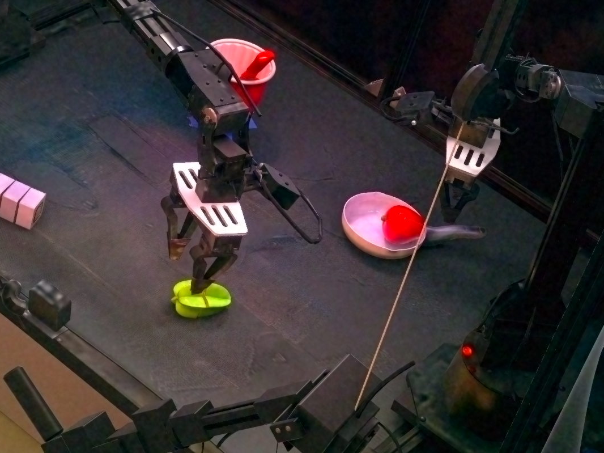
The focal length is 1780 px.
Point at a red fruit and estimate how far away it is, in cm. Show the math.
Location: (392, 214)
Edge pixels: (384, 215), (419, 215)
Apparent size = 419 - 384 = 35 px
Actual size ≈ 4.8 cm
Depth = focal length × actual size / apparent size = 1780 × 4.8 / 35 = 244.1 cm
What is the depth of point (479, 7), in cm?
249.4
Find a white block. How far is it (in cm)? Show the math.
Location: (26, 219)
Edge pixels: (22, 227), (37, 190)
Apparent size = √((37 - 22)² + (227 - 190)²) = 40 px
Actual size ≈ 5.0 cm
Depth = focal length × actual size / apparent size = 1780 × 5.0 / 40 = 222.5 cm
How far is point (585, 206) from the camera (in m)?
1.98
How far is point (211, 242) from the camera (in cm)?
207.6
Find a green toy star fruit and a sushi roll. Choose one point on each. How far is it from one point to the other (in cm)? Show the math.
Green toy star fruit: pixel (181, 291), depth ≈ 218.4 cm
Sushi roll: pixel (12, 200), depth ≈ 224.3 cm
Offset in the image plane ≈ 24.2 cm
Depth offset = 224.3 - 218.4 = 5.9 cm
Total distance = √(offset in the image plane² + depth offset²) = √(24.2² + 5.9²) = 24.9 cm
